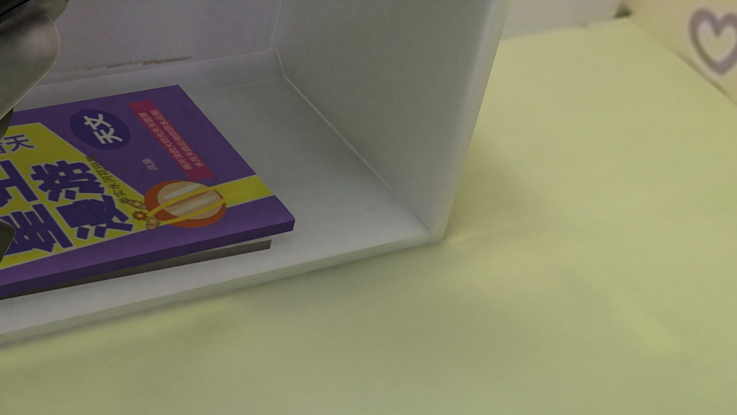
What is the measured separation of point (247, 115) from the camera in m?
1.151

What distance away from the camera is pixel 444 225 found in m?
1.090

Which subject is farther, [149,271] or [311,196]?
[311,196]

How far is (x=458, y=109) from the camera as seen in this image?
1.044 m

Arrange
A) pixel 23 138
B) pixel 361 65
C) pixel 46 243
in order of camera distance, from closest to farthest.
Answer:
pixel 46 243, pixel 23 138, pixel 361 65

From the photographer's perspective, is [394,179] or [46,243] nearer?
[46,243]

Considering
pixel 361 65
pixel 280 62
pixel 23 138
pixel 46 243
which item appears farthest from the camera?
pixel 280 62

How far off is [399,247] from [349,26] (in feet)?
0.474

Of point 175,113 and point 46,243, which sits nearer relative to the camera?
point 46,243

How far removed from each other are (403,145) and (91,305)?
9.00 inches

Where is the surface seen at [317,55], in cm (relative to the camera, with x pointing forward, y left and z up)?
(115.8, 3.2, 9.6)

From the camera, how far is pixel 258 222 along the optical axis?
3.390 ft

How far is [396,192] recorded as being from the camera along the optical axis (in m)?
1.113

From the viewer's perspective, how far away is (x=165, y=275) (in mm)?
1005

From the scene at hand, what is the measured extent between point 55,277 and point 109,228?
51 millimetres

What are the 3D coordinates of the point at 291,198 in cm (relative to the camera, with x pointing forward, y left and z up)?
(108.8, 4.6, 0.5)

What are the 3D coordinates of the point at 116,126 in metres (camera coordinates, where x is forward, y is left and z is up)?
(1.080, 0.150, 0.048)

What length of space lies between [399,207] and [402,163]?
0.027 meters

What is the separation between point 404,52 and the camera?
1078 mm

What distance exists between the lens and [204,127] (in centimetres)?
109.9

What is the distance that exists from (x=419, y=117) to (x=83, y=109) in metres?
0.201

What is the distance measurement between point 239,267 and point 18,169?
0.136 m

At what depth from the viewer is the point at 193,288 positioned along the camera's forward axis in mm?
1001
